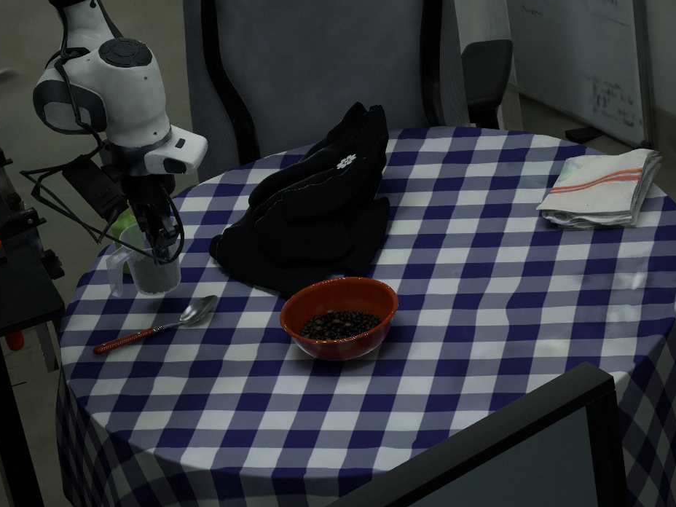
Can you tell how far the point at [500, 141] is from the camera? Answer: About 4.02 meters.
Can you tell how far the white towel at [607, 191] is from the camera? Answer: About 3.77 meters.
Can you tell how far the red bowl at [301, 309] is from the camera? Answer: About 3.62 meters.
